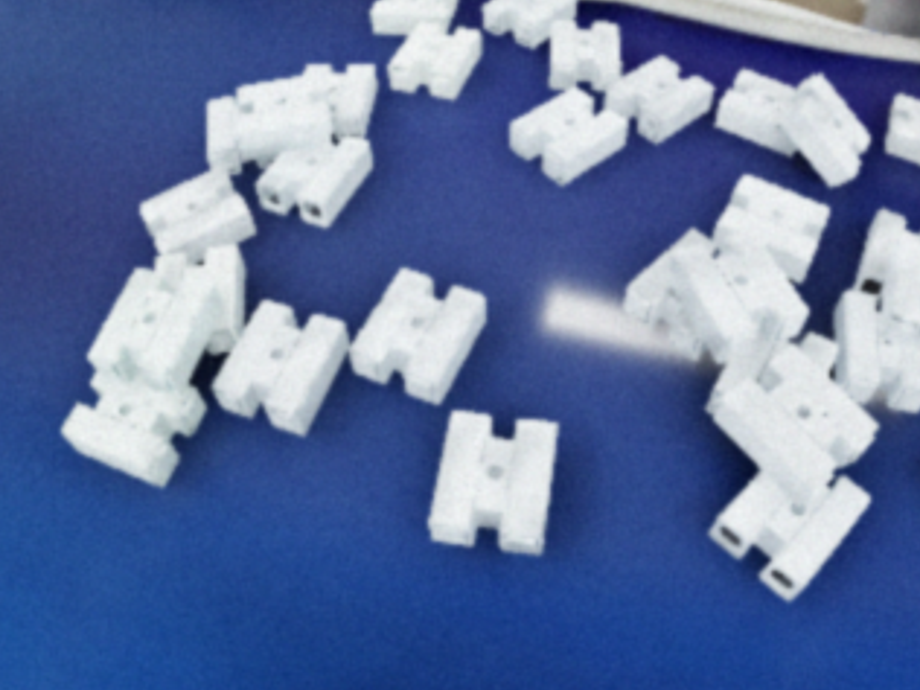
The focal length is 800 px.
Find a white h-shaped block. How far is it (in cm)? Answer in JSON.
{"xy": [470, 473], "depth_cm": 12.1}
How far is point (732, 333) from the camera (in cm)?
12.8
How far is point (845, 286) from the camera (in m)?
0.15
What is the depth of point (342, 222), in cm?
16.6
